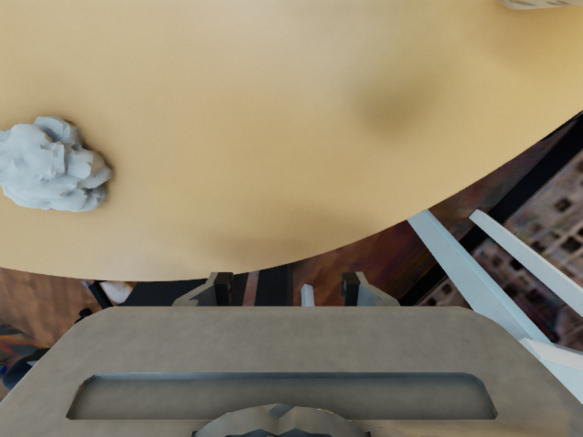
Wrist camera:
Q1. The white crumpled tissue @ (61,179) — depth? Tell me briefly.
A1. Seen from the camera, the white crumpled tissue @ (61,179) lies at a depth of 0.185 m.

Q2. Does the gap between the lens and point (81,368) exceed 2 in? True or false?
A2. True.

